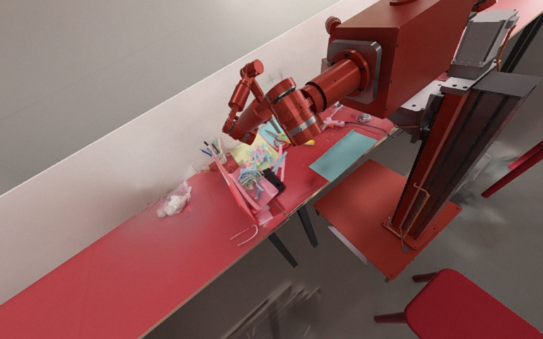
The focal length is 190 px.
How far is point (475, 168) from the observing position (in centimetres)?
125.5

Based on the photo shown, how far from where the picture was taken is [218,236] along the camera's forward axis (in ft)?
2.551

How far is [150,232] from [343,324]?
3.800ft

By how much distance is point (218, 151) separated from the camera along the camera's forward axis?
40.62 inches

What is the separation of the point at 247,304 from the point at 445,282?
1.093m

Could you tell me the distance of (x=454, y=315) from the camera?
25.26 inches

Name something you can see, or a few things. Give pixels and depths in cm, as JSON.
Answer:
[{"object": "red divider board", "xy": [230, 187], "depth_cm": 73.2}, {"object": "folded pink paper sheet", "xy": [267, 189], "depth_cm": 84.1}, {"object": "light blue paper sheet", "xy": [352, 141], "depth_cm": 88.4}, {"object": "yellow paper sheet", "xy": [244, 156], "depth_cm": 105.7}]

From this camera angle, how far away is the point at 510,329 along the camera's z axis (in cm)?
58.8

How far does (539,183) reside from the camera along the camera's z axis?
3.898ft

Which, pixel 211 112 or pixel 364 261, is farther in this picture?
pixel 364 261

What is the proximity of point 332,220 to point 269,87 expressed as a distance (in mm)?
883

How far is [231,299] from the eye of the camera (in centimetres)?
129.7

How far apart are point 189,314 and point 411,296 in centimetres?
143.2

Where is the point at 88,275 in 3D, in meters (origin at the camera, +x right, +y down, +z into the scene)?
(-0.843, 0.489, 0.852)

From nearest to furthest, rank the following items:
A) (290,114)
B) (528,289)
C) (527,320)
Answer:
(290,114) → (527,320) → (528,289)

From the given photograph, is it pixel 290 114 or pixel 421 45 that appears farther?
pixel 421 45

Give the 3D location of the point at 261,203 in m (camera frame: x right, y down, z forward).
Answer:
(-0.042, 0.150, 0.809)

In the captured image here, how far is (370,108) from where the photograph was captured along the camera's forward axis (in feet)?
1.796
